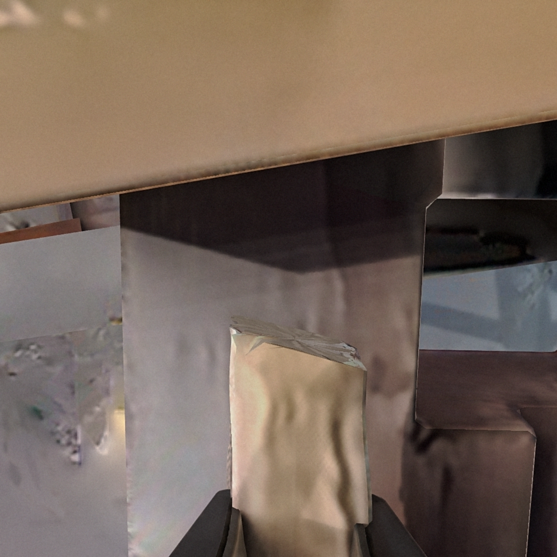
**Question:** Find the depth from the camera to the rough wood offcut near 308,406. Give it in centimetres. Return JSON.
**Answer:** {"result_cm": 8.4}

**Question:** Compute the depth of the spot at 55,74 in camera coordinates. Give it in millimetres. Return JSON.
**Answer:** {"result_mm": 69}

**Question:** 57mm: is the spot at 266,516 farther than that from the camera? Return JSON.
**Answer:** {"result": true}

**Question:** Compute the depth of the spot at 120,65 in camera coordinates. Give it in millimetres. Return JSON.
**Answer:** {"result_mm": 69}

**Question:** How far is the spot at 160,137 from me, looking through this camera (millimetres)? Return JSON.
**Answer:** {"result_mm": 70}

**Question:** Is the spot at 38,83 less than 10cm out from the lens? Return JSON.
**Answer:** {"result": true}

